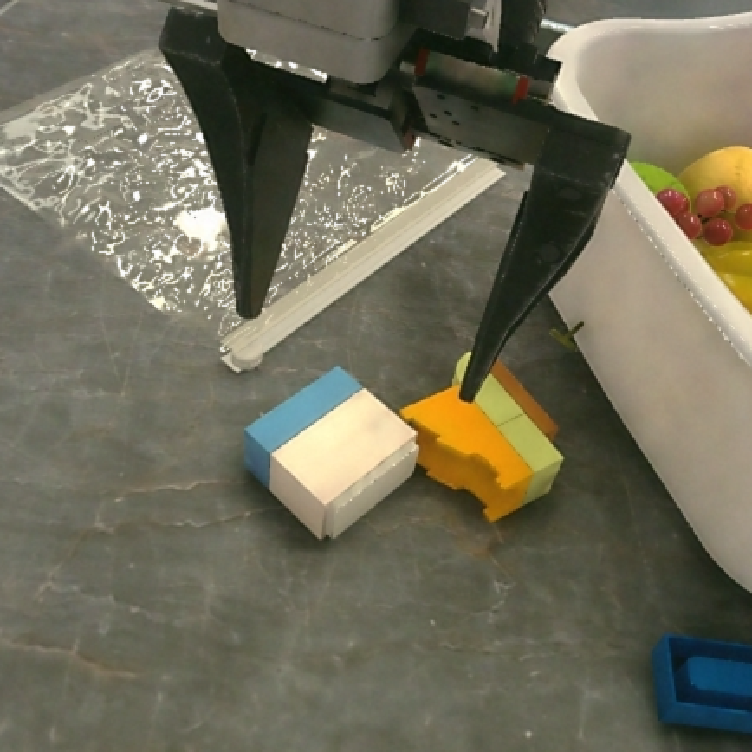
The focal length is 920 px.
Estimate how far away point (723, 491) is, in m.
0.425
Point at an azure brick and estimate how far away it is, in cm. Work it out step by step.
Position in the image: (260, 446)
Endpoints: (247, 467), (341, 368)
Span in pixels = sqrt((341 - 247)^2 + (467 - 368)^2) = 137 px
Actual span ≈ 7.0 cm
Depth = focal length * actual span / span in pixels = 920 * 7.0 / 137 = 47.0 cm
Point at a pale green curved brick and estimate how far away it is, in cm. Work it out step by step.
Position in the image: (544, 470)
Endpoints: (495, 377), (547, 492)
Span in pixels = sqrt((547 - 495)^2 + (492 - 377)^2) = 126 px
Actual span ≈ 6.5 cm
Depth = focal length * actual span / span in pixels = 920 * 6.5 / 126 = 47.5 cm
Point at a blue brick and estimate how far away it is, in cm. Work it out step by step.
Position in the image: (713, 680)
Endpoints: (730, 730), (742, 644)
Span in pixels = sqrt((742 - 730)^2 + (730 - 644)^2) = 87 px
Actual span ≈ 3.7 cm
Depth = focal length * actual span / span in pixels = 920 * 3.7 / 87 = 39.1 cm
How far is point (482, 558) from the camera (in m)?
0.452
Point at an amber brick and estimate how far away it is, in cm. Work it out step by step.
Position in the image: (466, 444)
Endpoints: (420, 402), (511, 511)
Span in pixels = sqrt((511 - 420)^2 + (511 - 402)^2) = 142 px
Actual span ≈ 7.1 cm
Depth = focal length * actual span / span in pixels = 920 * 7.1 / 142 = 46.0 cm
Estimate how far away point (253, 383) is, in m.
0.509
